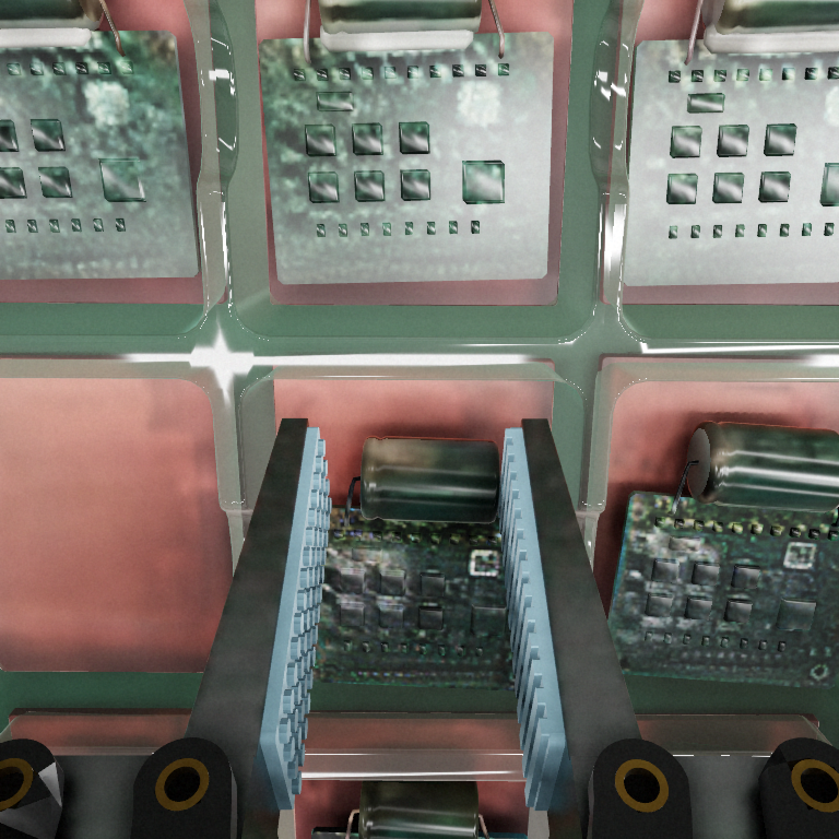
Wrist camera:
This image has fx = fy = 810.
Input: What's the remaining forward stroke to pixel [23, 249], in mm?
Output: 29 millimetres
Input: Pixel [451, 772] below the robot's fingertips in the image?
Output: yes
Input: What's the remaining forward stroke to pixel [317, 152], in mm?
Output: 34 millimetres
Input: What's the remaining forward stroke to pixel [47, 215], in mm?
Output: 31 millimetres
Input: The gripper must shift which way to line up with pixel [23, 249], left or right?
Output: left
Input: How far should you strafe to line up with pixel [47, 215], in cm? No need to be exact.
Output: 7 centimetres to the left
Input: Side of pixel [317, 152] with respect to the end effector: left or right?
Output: left
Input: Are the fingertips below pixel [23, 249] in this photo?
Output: yes
